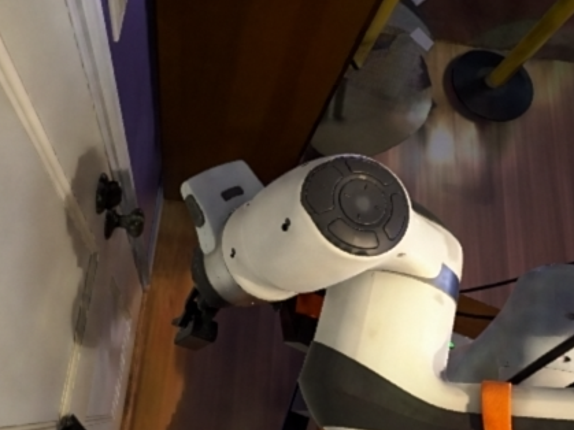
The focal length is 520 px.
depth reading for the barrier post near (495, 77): 2.24 m
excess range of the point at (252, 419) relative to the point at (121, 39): 0.86 m
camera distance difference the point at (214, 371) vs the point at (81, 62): 1.11 m
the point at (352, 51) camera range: 1.09 m
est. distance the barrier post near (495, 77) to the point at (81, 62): 2.01 m
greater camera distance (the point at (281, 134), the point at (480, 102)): The point at (480, 102)
